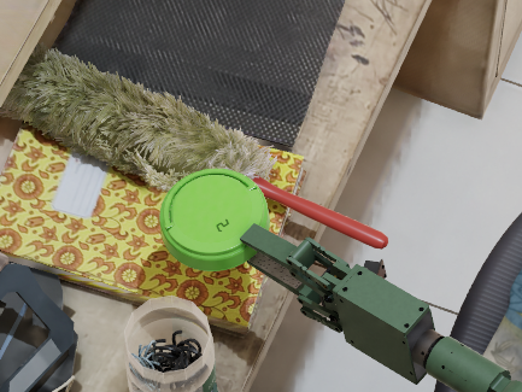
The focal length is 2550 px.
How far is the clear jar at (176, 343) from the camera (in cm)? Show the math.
Real size ≈ 9.1 cm
Endpoints: (124, 343), (213, 343)
Apparent size = 213 − 124 = 89 px
Distance from the camera = focal length × real size / apparent size = 2550 × 9.1 / 89 = 260.7 cm
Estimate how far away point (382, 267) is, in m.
2.567
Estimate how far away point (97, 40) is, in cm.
295.1
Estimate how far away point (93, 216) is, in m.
2.803
